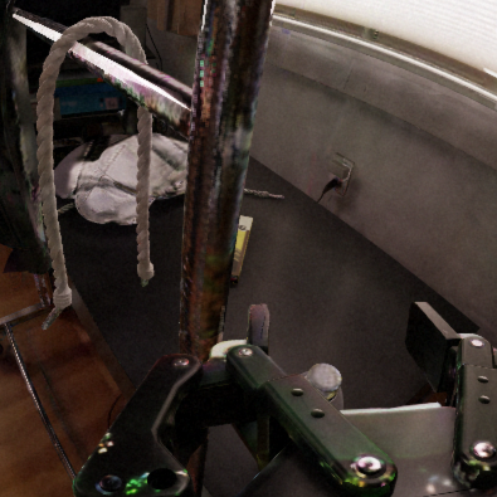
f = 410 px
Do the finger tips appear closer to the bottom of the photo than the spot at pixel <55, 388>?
No
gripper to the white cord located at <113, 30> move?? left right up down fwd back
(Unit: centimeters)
Left: 13.2 cm, up: 15.4 cm, forward: 11.8 cm
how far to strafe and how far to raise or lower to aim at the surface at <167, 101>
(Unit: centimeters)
Left: 7.2 cm, up: 9.1 cm
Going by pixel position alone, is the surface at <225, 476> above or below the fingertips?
Below
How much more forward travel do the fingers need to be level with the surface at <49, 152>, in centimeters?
Approx. 11.6 cm
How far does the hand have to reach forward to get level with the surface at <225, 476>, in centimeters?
Approx. 18.6 cm
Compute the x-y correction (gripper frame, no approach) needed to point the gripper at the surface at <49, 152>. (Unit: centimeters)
Left: 18.2 cm, up: 7.2 cm
